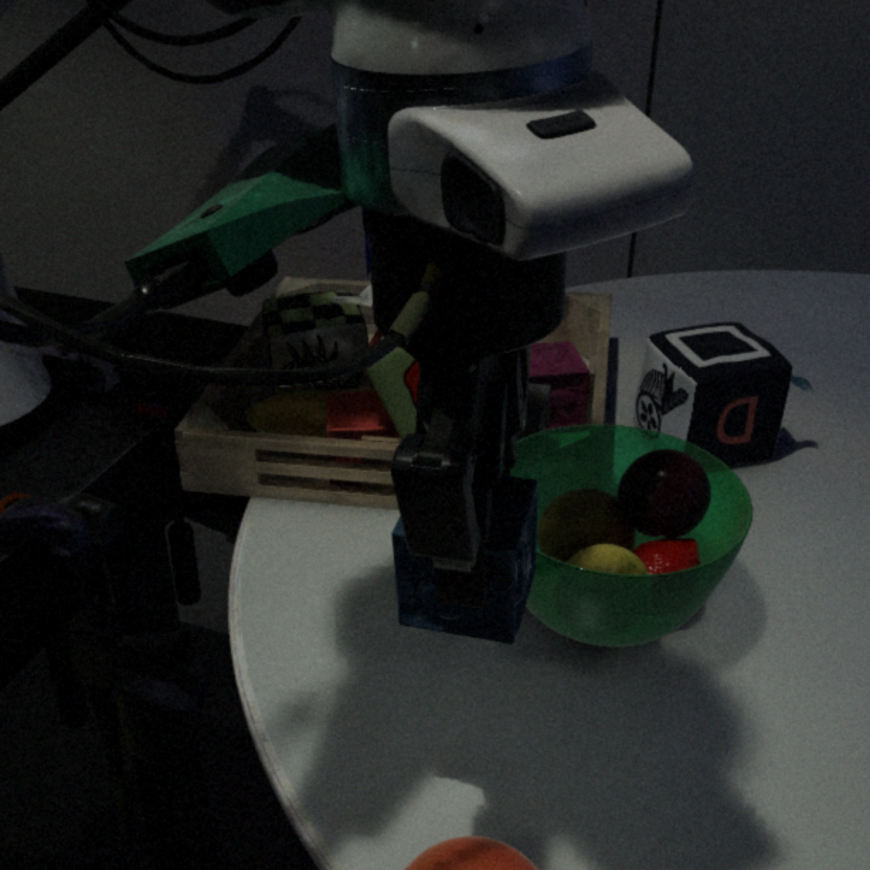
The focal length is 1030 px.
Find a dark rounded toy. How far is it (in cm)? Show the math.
Pixel: (658, 506)
Endpoints: (617, 493), (710, 493)
Size in the image = 710 − 617 = 93 px
True size ≈ 5.4 cm
Distance from the camera = focal length × true size ÷ size in the image = 1030 × 5.4 ÷ 93 = 59.8 cm
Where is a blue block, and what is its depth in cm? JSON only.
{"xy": [519, 532], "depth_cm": 44.1}
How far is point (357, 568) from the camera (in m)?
0.682
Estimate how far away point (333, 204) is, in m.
0.375
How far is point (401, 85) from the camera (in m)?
0.324
